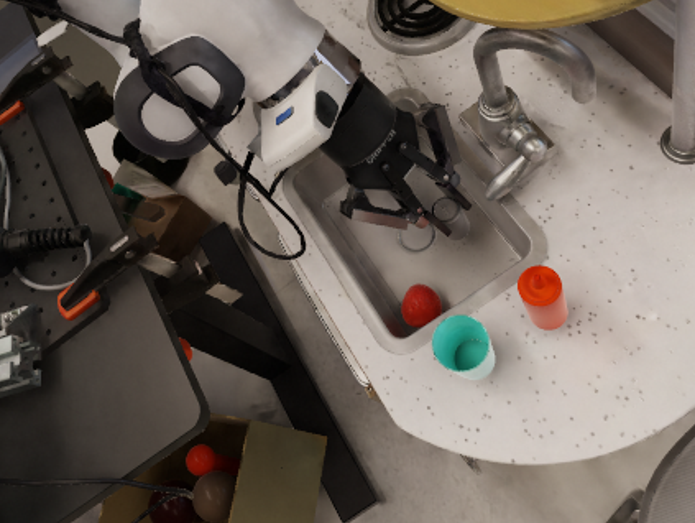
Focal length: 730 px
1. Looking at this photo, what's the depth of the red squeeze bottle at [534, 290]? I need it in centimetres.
59.3 cm
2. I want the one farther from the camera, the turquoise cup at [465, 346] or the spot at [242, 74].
The turquoise cup at [465, 346]
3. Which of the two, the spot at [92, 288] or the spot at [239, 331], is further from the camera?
The spot at [239, 331]
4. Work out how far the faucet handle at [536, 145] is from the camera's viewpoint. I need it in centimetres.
66.8 cm
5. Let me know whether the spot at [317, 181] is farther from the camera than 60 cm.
Yep
